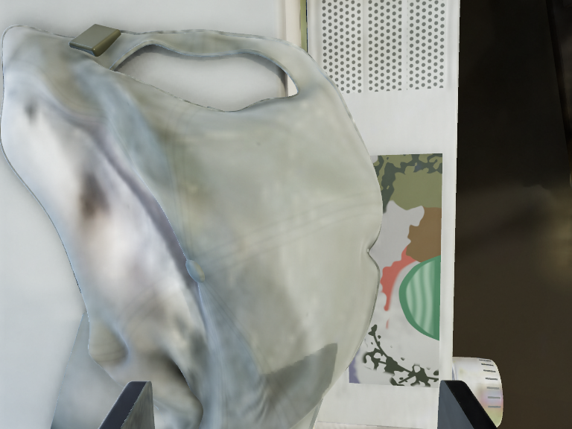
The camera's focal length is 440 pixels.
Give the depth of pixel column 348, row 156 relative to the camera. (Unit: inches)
7.2 in

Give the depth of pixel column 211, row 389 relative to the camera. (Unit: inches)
7.5 in

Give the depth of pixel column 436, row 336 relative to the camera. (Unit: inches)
14.6 in

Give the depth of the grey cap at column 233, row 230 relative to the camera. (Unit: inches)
5.9 in

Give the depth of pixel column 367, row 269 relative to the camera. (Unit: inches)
7.6 in

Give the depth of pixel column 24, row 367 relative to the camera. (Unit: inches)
9.5 in

